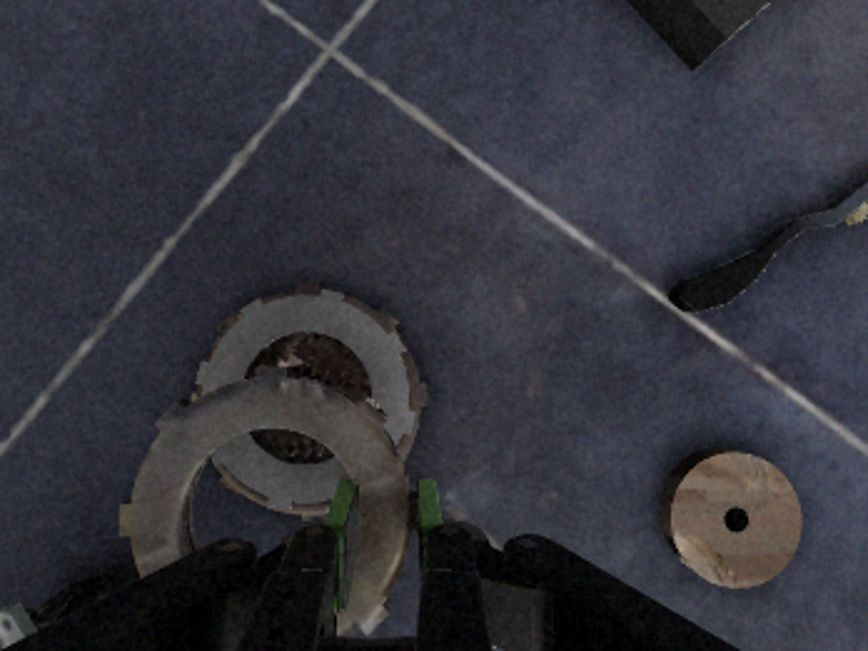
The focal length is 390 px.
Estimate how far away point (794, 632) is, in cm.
19.4
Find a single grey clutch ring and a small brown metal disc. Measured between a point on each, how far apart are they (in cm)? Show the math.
Single grey clutch ring: pixel (392, 370), depth ~ 18.9 cm
Small brown metal disc: pixel (734, 472), depth ~ 18.8 cm
Offset in the image plane ~ 17.3 cm
Depth offset = 18.9 - 18.8 = 0.1 cm
Total distance = sqrt(offset in the image plane**2 + depth offset**2) = sqrt(17.3**2 + 0.1**2) = 17.3 cm
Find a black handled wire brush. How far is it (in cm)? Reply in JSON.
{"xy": [846, 203], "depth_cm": 19.4}
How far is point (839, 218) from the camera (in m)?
0.194
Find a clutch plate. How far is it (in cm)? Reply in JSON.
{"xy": [208, 417], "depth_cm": 13.6}
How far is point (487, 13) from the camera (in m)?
0.205
